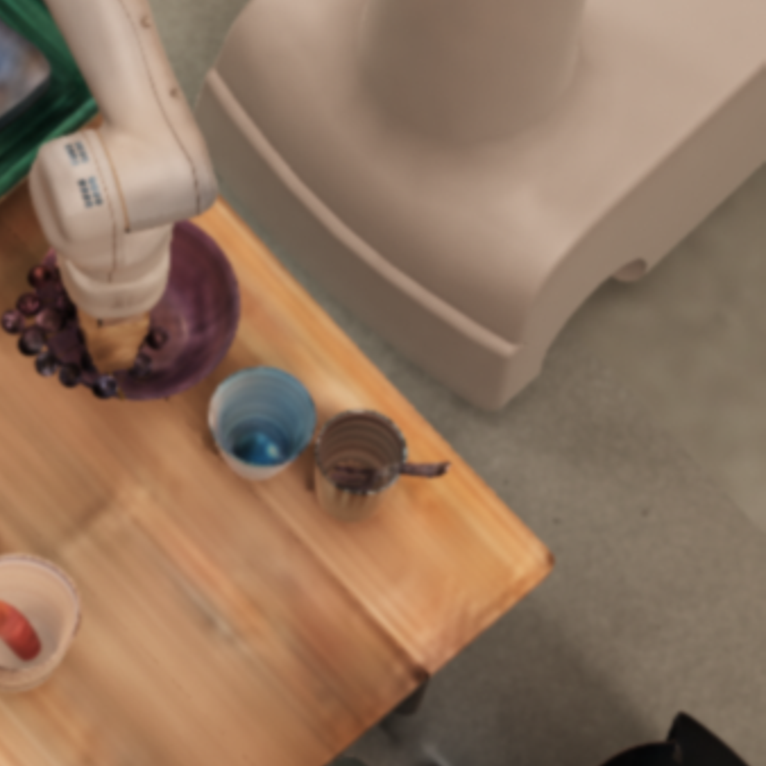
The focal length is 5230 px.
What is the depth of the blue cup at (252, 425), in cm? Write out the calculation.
Physical size ~ 8.7 cm
Edges: (222, 456), (298, 379)
Size in the image = sqrt((298 - 222)**2 + (456 - 379)**2) = 108 px
Distance = focal length * physical size / size in the image = 5230 * 8.7 / 108 = 421.3 cm
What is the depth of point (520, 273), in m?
4.321
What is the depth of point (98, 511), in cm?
403.3
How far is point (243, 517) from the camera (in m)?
4.031
